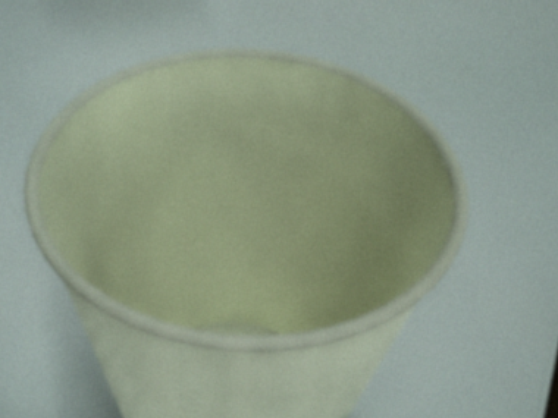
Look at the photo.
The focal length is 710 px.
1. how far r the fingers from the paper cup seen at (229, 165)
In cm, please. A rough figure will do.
8 cm
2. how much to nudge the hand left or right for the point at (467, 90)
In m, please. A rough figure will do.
0.09 m to the right
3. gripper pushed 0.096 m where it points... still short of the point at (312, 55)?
Yes
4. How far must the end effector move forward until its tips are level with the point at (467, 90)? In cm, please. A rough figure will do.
22 cm
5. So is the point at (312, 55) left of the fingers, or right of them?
Right
